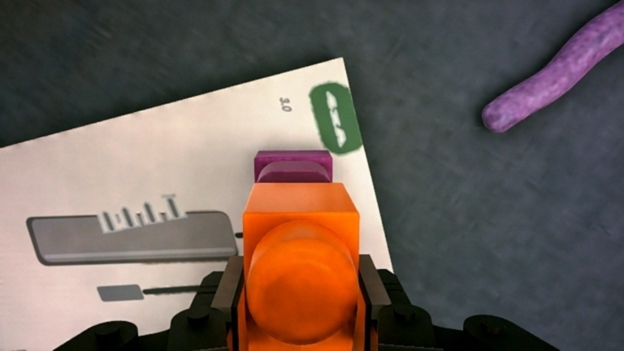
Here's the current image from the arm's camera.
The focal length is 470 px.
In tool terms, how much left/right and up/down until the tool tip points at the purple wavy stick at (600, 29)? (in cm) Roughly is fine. right: 13 / up: 9
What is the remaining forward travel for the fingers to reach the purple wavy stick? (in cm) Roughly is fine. 7
